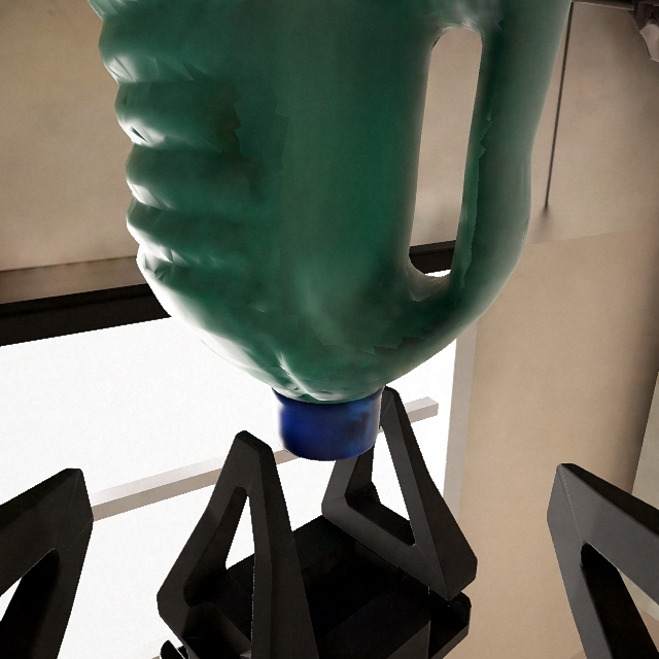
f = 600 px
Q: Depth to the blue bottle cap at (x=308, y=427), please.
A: 16.7 cm
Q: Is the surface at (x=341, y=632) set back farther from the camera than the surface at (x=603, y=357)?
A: no
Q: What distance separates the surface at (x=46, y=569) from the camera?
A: 10.1 cm
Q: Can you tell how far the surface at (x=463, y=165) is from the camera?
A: 57.7 cm
